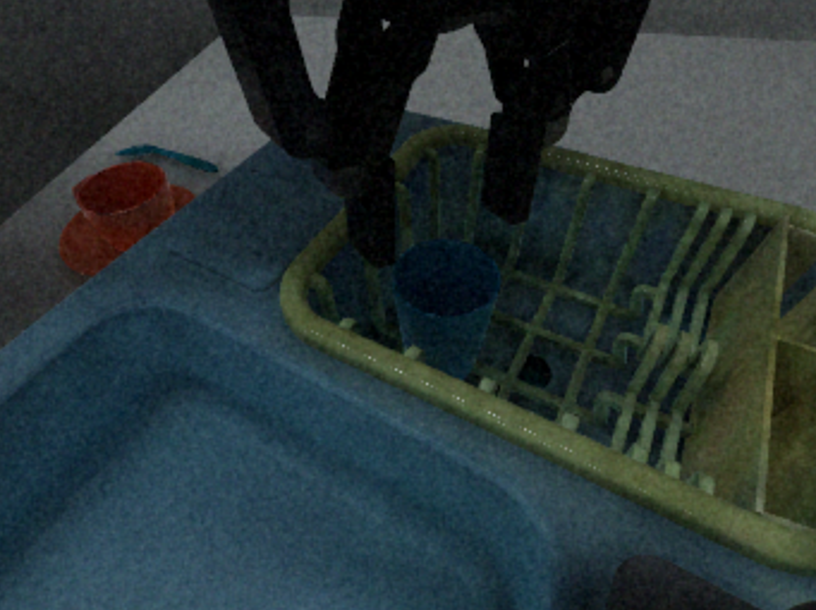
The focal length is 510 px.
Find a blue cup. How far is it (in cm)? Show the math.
Pixel: (443, 326)
Edges: (392, 287), (490, 319)
Apparent size = √((490 - 392)² + (319 - 287)²) = 103 px
True size ≈ 3.7 cm
Distance from the camera = focal length · true size / apparent size = 510 · 3.7 / 103 = 18.3 cm
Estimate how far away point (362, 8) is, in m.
0.144
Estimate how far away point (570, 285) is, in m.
0.260
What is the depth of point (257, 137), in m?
0.456
